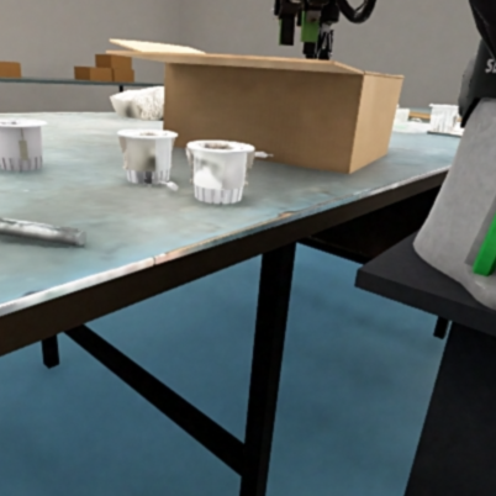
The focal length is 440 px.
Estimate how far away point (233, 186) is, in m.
0.42
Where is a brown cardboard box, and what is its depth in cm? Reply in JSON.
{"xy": [283, 93], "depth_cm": 61.9}
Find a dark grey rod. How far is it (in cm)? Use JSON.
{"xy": [49, 231], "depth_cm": 30.4}
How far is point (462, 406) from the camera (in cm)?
30.3
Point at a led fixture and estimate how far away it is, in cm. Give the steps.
Position in the image: (227, 165)
Endpoints: (191, 172), (246, 172)
Apparent size = 246 - 191 = 55 px
Real size ≈ 5.5 cm
Depth = focal length * real size / apparent size = 440 * 5.5 / 55 = 44.0 cm
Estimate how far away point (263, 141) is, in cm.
65.8
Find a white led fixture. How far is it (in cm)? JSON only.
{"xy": [15, 153], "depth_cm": 50.3}
